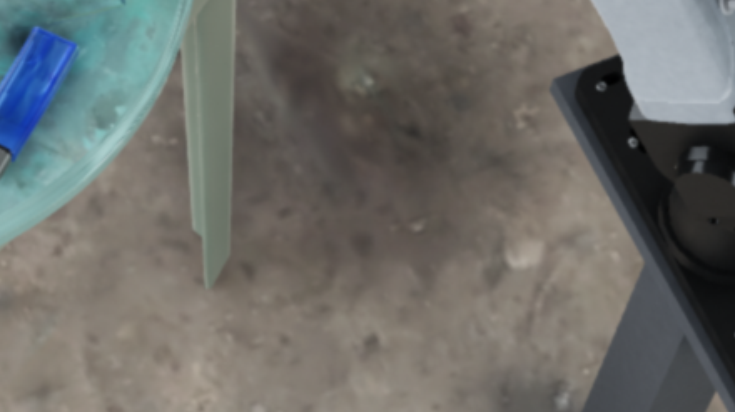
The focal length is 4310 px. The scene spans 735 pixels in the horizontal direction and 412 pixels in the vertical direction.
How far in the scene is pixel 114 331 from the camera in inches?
99.43

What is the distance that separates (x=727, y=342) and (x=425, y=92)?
2.066ft

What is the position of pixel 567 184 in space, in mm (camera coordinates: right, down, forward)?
(121, -13, 2607)

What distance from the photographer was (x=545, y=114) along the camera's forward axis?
2.63m

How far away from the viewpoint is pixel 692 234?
2.02 meters

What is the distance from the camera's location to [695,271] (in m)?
2.03

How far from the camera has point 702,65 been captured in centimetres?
188.5

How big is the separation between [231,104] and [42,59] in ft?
1.06

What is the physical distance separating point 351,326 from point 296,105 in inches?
5.83

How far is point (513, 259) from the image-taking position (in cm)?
258.0

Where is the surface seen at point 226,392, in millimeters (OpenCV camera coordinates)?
(-82, 109, 2518)

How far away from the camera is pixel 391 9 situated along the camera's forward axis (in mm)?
2644

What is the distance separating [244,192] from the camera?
2.58 meters
